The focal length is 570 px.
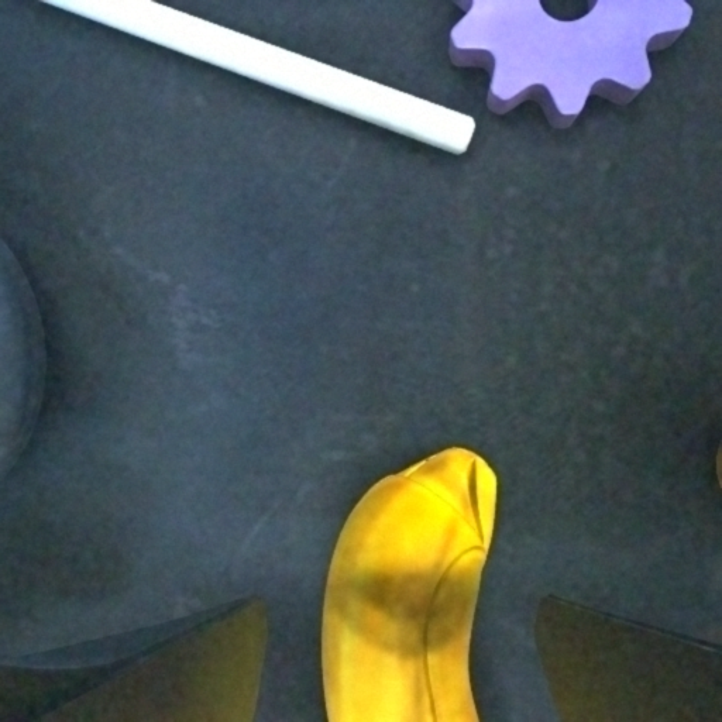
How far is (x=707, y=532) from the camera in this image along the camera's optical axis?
0.136 m

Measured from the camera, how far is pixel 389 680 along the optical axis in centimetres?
11.2

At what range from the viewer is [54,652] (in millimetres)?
56

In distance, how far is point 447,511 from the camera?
0.116 m

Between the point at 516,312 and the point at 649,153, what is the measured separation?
0.158 feet

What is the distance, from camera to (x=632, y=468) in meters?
0.138

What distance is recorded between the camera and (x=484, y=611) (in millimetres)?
143

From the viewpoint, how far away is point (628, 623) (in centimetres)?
7.7

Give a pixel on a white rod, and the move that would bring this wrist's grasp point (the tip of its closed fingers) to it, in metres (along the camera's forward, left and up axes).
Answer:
(339, 86), offset (0.019, 0.013, 0.115)

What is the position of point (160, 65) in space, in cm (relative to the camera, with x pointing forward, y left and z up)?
(14.6, 5.2, 7.6)

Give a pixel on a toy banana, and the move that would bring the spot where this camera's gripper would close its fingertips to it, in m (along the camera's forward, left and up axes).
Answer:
(415, 540), offset (-0.002, -0.003, 0.015)

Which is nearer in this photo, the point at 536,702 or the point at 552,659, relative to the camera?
the point at 552,659

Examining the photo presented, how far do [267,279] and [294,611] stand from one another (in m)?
0.087

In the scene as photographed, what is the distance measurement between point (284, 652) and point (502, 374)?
0.093m

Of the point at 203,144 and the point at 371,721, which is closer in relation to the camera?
the point at 371,721

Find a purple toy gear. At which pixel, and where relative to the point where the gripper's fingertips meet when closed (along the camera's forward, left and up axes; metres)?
(631, 27), offset (0.011, -0.051, 0.124)

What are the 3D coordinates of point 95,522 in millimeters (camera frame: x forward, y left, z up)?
(154, 72, -44)

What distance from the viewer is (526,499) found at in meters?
0.141

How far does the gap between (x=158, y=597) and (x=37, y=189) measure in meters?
0.114
